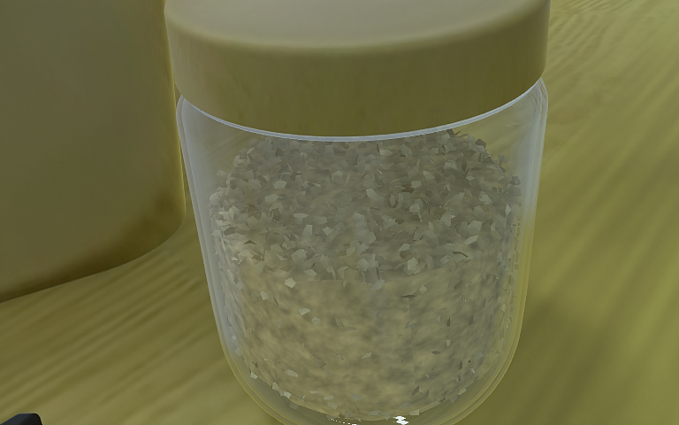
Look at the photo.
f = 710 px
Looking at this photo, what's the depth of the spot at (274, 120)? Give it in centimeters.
12.9 centimeters
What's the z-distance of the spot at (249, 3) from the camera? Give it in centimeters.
14.6 centimeters
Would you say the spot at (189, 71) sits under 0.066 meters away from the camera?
nope
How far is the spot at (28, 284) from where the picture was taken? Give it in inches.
9.7 inches
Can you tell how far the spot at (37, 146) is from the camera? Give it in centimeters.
22.1 centimeters
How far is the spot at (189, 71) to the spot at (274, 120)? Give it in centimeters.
2.2 centimeters
